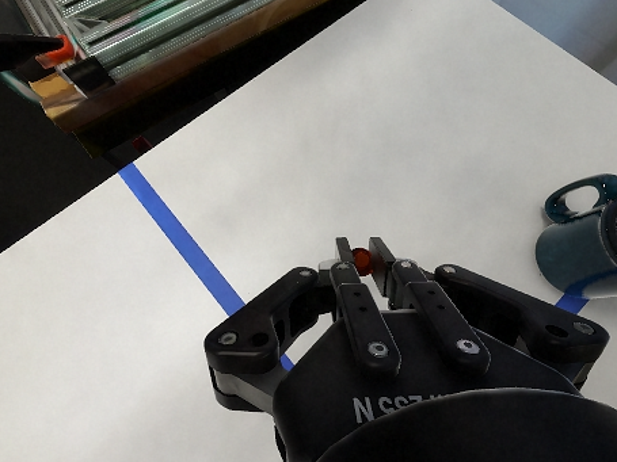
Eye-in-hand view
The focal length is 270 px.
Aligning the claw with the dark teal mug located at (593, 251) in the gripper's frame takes 24.4 centimetres right and 3.6 centimetres down.
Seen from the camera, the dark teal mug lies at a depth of 25.9 centimetres.
